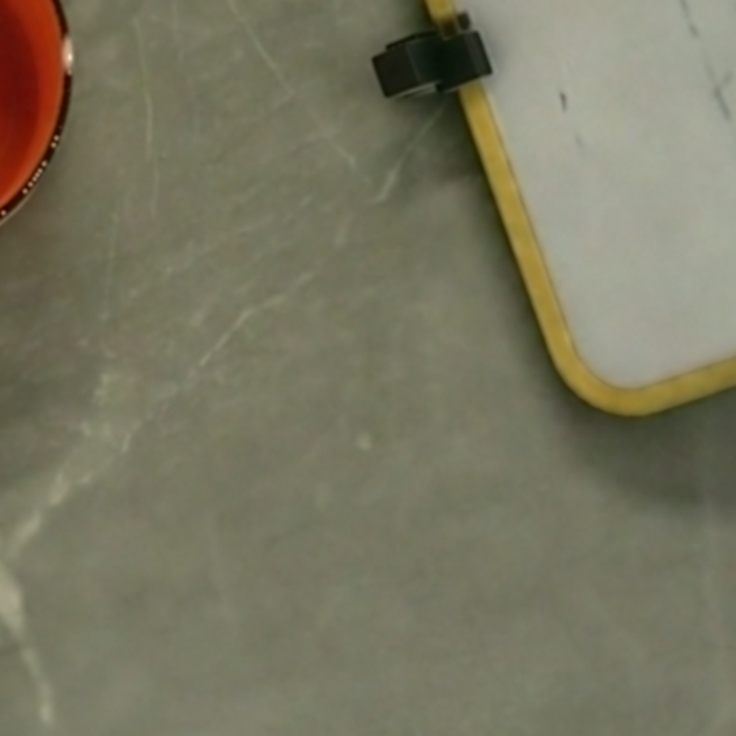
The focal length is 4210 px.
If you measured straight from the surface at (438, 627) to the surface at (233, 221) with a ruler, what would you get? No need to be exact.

Best guess: 4in.

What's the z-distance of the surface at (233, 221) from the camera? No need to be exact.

About 41in from the camera.

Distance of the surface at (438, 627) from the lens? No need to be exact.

It's 41in away.

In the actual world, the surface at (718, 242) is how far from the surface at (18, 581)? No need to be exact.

The distance is about 8in.

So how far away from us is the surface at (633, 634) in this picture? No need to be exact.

Roughly 42in.

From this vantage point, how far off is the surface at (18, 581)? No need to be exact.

Close to 41in.

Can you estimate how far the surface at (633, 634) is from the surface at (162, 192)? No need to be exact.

6in

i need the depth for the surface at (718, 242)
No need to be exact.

It's about 40in away.

